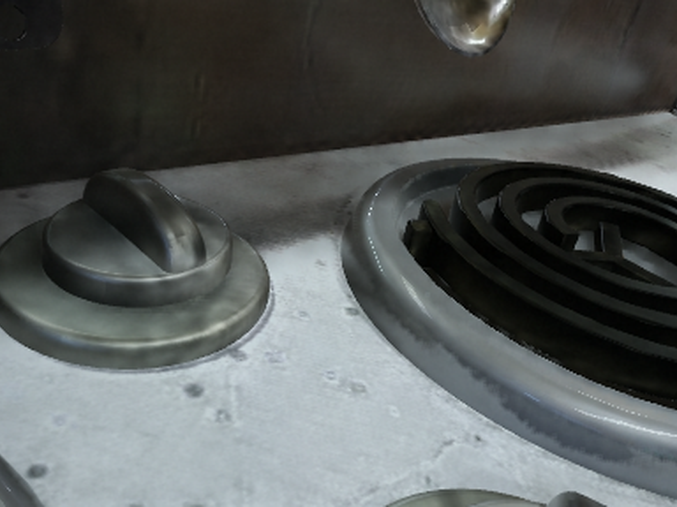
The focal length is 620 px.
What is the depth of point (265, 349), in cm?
11.5
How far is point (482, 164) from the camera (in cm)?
20.0
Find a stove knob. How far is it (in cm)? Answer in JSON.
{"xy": [166, 259], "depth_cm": 10.9}
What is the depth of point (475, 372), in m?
0.11
